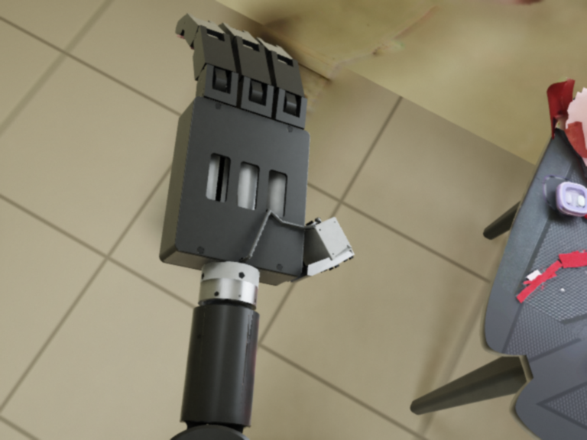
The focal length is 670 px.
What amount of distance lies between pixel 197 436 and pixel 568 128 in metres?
0.989

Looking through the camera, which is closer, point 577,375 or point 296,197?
point 296,197

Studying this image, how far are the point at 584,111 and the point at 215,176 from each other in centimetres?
85.7

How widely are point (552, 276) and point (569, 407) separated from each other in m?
0.203

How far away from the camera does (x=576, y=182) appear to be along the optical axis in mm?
1139

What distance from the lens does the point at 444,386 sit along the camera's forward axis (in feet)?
4.774

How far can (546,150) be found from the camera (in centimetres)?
115.7

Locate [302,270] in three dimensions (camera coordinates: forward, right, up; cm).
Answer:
(53.1, 0.7, -4.0)

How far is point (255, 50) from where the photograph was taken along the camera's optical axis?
23.67 inches

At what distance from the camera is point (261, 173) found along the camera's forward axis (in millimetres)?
538

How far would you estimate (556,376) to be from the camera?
101.7 cm

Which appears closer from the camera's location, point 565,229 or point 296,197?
point 296,197

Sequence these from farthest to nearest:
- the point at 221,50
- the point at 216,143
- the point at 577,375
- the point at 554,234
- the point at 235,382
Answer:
the point at 554,234 > the point at 577,375 > the point at 221,50 > the point at 216,143 > the point at 235,382

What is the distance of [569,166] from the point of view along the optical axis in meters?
1.149

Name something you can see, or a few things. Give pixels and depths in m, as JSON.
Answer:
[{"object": "dark red cloth", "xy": [563, 88], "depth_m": 1.182}, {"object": "lilac earbud case", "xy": [569, 204], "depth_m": 1.093}, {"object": "long red fabric strip", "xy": [535, 283], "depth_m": 1.065}]

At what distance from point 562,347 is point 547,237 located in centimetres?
18.1

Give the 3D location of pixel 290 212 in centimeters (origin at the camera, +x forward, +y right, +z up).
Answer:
(54.1, -0.3, 0.6)

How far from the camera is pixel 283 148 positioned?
0.556 metres
